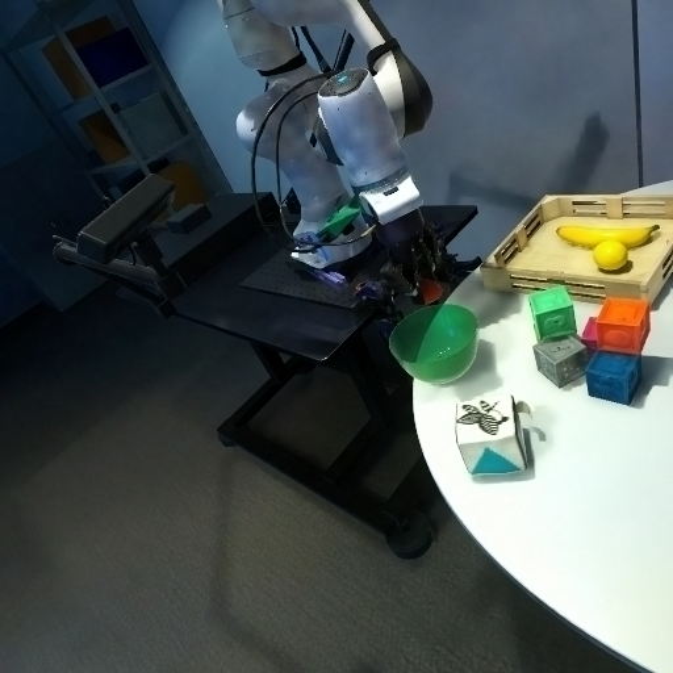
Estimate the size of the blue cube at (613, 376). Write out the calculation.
True size ≈ 6.8 cm
Edge pixels: (610, 400), (617, 352)
Size in the image = sqrt((617 - 610)^2 + (400 - 352)^2) = 49 px
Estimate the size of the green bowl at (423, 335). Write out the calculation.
True size ≈ 15.2 cm
Edge pixels: (389, 343), (477, 343)
Size in the image = 477 - 389 = 88 px
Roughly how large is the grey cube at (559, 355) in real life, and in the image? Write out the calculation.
True size ≈ 7.1 cm
Edge pixels: (551, 338), (573, 381)
Size in the image = sqrt((573 - 551)^2 + (381 - 338)^2) = 48 px
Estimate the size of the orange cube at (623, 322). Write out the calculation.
True size ≈ 7.4 cm
Edge pixels: (621, 352), (625, 298)
Size in the image = sqrt((625 - 621)^2 + (352 - 298)^2) = 54 px
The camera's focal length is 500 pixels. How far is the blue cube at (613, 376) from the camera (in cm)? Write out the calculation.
Depth = focal length * true size / size in the image = 500 * 6.8 / 49 = 69.4 cm
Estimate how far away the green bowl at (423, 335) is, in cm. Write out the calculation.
Depth = focal length * true size / size in the image = 500 * 15.2 / 88 = 86.4 cm
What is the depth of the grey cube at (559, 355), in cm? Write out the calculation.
Depth = focal length * true size / size in the image = 500 * 7.1 / 48 = 74.0 cm
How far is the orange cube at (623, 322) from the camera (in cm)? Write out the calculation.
Depth = focal length * true size / size in the image = 500 * 7.4 / 54 = 68.5 cm
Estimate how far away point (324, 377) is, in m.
2.230
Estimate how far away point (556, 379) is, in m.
0.750
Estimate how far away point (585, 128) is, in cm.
161.1
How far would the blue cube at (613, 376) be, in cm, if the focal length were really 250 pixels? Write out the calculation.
Depth = focal length * true size / size in the image = 250 * 6.8 / 49 = 34.7 cm
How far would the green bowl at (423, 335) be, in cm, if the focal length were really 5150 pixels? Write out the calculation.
Depth = focal length * true size / size in the image = 5150 * 15.2 / 88 = 889.5 cm
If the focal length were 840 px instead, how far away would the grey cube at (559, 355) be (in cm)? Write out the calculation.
Depth = focal length * true size / size in the image = 840 * 7.1 / 48 = 124.2 cm
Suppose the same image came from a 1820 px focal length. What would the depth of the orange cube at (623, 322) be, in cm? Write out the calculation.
Depth = focal length * true size / size in the image = 1820 * 7.4 / 54 = 249.4 cm
